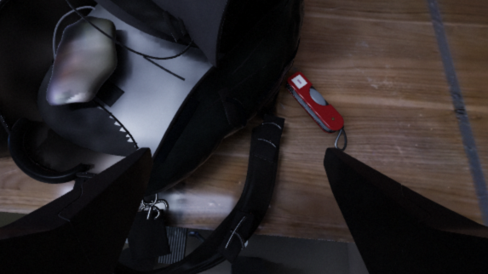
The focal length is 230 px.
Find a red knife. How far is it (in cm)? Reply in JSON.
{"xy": [325, 121], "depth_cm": 35.0}
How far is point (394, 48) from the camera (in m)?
0.42
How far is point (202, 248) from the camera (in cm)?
30.5
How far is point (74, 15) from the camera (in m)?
0.39
